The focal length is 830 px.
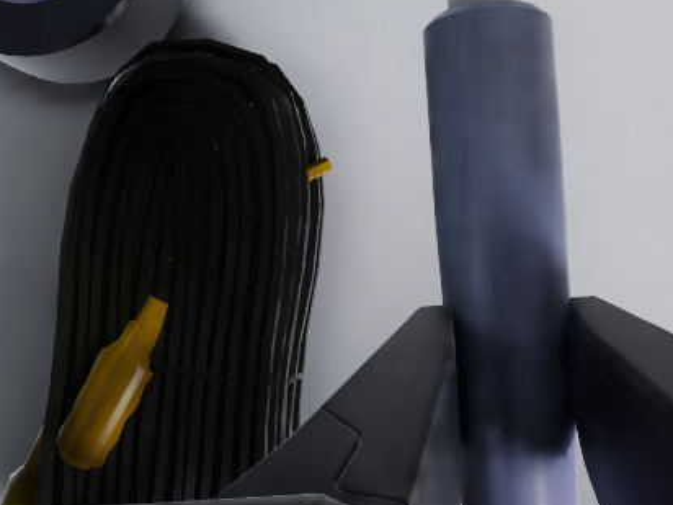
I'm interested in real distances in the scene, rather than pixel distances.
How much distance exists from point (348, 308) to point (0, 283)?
2.96 inches

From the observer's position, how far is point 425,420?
70 mm

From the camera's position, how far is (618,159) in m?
0.170

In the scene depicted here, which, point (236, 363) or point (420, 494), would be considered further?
point (236, 363)

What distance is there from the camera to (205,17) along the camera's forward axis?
18.2 centimetres

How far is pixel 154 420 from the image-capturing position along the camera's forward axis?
0.147m

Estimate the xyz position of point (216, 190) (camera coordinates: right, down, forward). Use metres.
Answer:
(-0.021, -0.011, 0.146)

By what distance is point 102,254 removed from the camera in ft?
0.488

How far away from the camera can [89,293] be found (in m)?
0.149

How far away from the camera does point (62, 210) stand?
0.602ft

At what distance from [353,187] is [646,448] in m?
0.109

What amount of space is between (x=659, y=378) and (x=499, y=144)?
0.116ft

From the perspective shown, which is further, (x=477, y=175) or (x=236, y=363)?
(x=236, y=363)

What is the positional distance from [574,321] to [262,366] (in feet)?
0.211

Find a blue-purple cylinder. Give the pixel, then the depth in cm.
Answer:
(515,59), 9.8 cm

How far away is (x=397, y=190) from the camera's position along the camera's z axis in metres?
0.175

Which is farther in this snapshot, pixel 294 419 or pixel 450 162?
pixel 294 419

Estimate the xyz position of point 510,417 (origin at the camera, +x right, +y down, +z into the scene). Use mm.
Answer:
(21, 20, 97)
